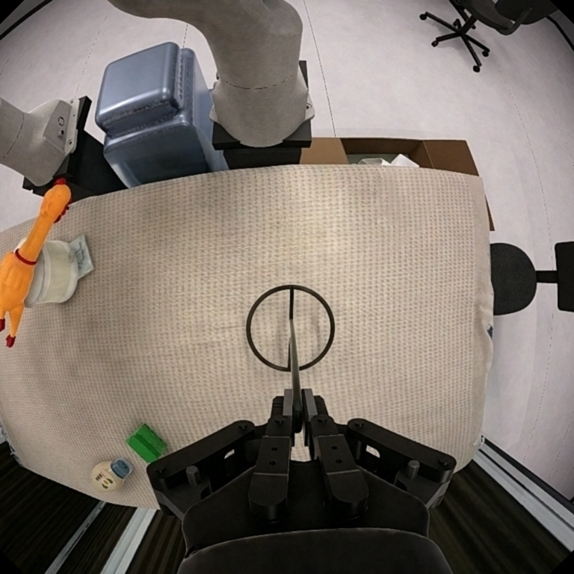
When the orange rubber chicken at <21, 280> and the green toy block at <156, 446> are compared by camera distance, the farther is the green toy block.
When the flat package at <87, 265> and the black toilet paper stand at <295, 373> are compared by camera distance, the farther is the flat package.
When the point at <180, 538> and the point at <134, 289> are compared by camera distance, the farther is the point at <180, 538>.
